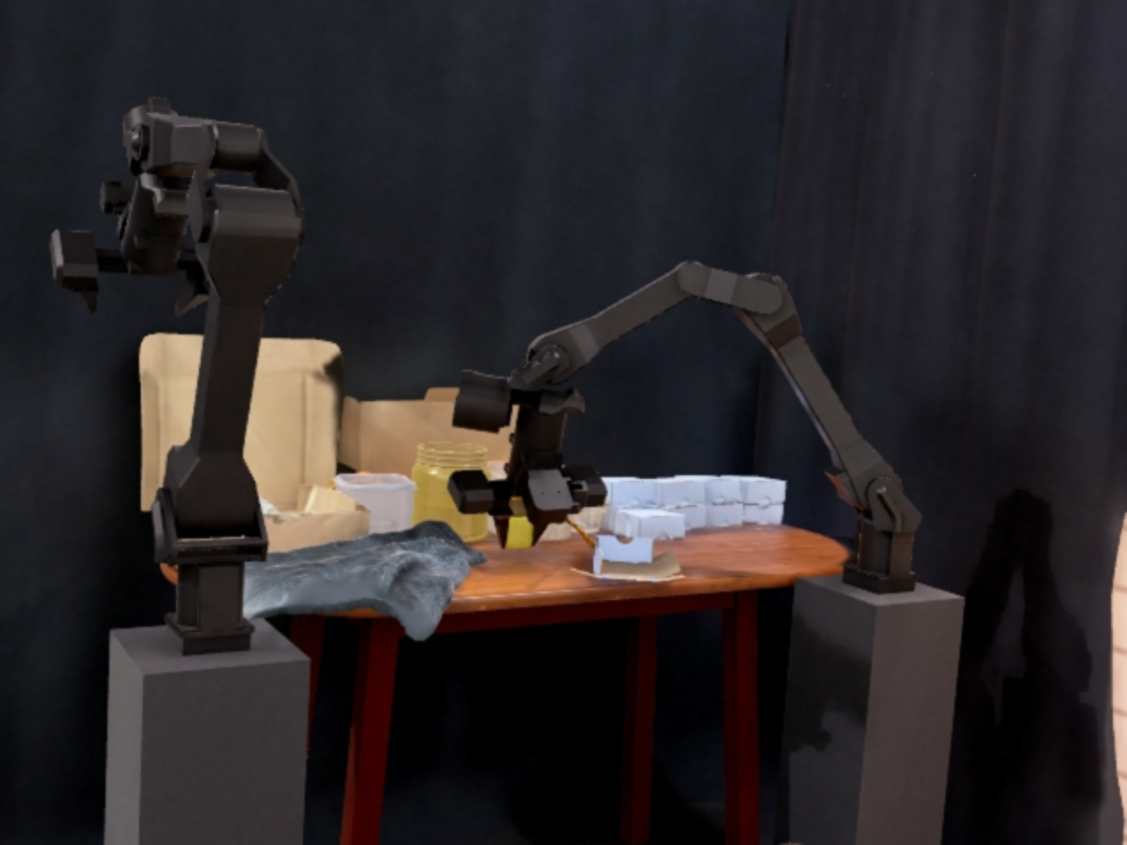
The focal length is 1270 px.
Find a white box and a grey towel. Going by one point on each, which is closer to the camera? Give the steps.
White box: pixel (666, 529), depth ≈ 170.5 cm
Grey towel: pixel (407, 560), depth ≈ 135.0 cm
Compare the depths: 135.0 < 170.5
Closer: grey towel
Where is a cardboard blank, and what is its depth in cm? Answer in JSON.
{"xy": [624, 557], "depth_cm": 154.5}
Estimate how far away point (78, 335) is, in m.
1.614
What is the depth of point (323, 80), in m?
1.721
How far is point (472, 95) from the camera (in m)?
1.841
